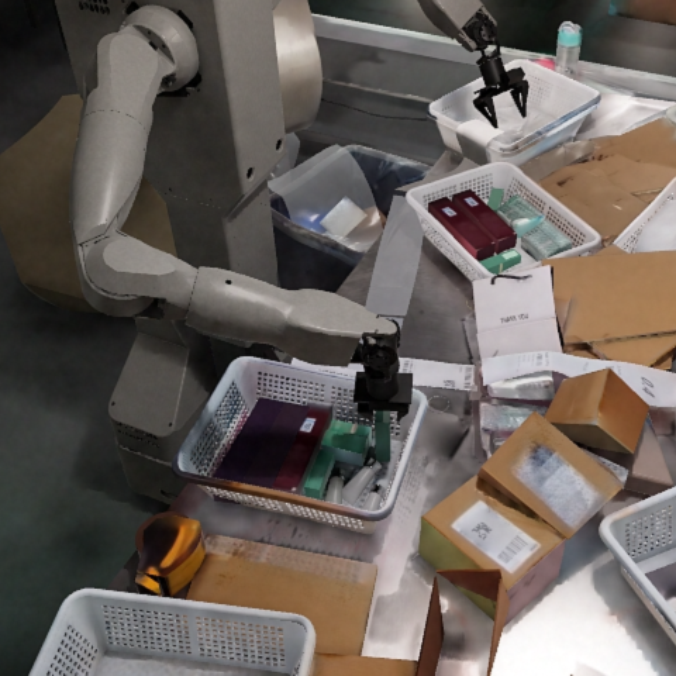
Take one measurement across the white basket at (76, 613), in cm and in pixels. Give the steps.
Actual size ≈ 40.1 cm
Opposite edges: (49, 632), (315, 632)
Size in the image = 315 - 49 = 266 px
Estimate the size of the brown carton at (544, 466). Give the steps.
Actual size ≈ 19.1 cm
Opposite edges: (506, 439), (602, 508)
Size in the image = sqrt((602 - 506)^2 + (508 - 439)^2) = 118 px
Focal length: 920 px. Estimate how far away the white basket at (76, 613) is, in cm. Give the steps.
Depth = focal length * actual size / size in the image = 920 * 40.1 / 266 = 138.7 cm
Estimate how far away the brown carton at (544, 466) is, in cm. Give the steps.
Depth = focal length * actual size / size in the image = 920 * 19.1 / 118 = 148.9 cm
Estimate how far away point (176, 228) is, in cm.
204.9
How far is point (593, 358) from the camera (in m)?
1.823
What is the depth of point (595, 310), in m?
1.879
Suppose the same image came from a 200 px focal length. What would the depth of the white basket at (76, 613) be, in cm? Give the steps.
Depth = focal length * actual size / size in the image = 200 * 40.1 / 266 = 30.2 cm
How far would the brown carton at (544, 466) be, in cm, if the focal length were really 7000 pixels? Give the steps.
Depth = focal length * actual size / size in the image = 7000 * 19.1 / 118 = 1133.1 cm
